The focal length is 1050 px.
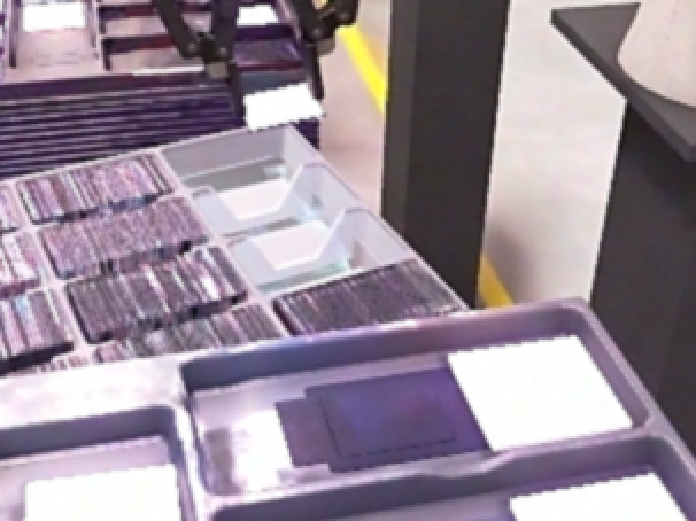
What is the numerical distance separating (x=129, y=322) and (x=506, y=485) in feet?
0.884

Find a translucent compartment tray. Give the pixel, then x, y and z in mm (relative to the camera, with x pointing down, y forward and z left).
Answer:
(258, 228), at (-21, 691, 59)

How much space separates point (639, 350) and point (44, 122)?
1.695ft

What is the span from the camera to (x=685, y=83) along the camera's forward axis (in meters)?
0.713

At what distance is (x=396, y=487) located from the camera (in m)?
0.324

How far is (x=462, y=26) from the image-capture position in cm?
142.6

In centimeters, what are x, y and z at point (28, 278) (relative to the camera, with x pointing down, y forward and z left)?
(1.0, 57.2, 17.5)

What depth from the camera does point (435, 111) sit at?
1.496m

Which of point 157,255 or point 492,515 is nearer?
point 492,515

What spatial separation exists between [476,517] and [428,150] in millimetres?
1231

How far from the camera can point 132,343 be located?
1.748ft

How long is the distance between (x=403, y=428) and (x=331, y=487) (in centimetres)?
4.4

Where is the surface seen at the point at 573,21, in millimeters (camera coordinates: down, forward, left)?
(-190, 828, -178)

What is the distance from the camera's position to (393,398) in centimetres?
36.5

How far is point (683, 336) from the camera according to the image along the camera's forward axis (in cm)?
84.5

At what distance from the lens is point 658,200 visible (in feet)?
2.730
